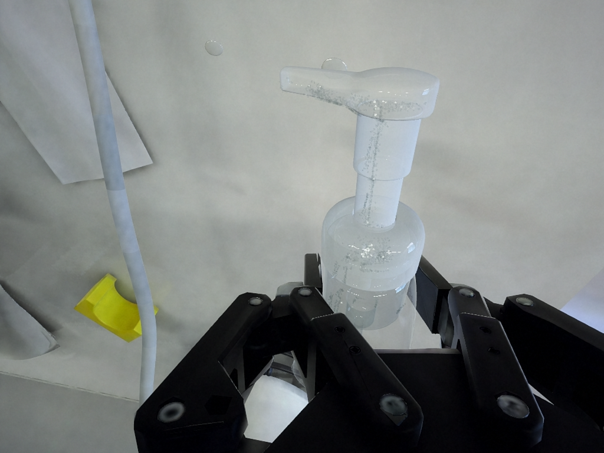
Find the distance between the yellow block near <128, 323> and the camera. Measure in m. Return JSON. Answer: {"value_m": 0.311}
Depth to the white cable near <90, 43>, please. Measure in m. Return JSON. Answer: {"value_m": 0.133}
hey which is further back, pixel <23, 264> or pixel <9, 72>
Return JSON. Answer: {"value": "pixel <23, 264>"}
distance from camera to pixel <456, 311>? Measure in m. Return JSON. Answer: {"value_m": 0.108}
